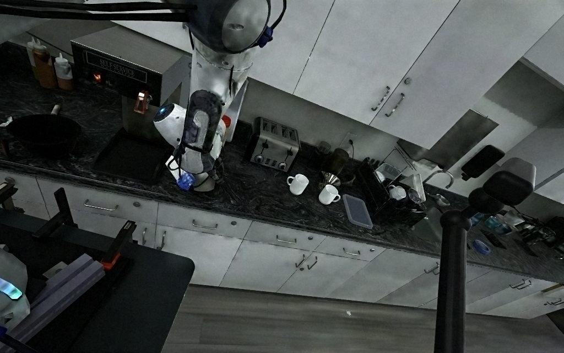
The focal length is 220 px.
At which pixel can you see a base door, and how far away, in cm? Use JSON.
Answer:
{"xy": [266, 259], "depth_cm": 124.4}

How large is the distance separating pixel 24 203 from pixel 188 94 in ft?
2.520

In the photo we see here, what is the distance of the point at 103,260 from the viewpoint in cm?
45.2

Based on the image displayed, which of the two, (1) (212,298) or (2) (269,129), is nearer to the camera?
(2) (269,129)

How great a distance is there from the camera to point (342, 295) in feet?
5.452

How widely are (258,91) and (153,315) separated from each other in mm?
1098

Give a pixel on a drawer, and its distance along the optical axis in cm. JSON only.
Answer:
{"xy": [95, 197], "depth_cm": 85.7}

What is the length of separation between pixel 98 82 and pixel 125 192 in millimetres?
397

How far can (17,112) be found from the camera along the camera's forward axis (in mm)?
872

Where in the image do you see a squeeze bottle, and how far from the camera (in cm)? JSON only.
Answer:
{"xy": [44, 62], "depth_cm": 96.3}

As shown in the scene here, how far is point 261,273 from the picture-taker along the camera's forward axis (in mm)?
1352

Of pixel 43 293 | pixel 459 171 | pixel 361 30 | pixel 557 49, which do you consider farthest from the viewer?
pixel 459 171

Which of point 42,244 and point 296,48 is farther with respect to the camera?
point 296,48

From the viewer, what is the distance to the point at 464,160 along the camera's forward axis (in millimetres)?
1668

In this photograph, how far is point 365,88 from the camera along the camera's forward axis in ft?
3.052

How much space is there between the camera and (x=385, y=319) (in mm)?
1864

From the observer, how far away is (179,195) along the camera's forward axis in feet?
2.919

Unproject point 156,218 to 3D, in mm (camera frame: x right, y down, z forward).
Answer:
(-546, 181, 960)

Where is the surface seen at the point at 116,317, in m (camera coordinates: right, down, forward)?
(-0.313, 0.267, 0.416)

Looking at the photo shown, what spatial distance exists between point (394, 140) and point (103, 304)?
1.628 meters
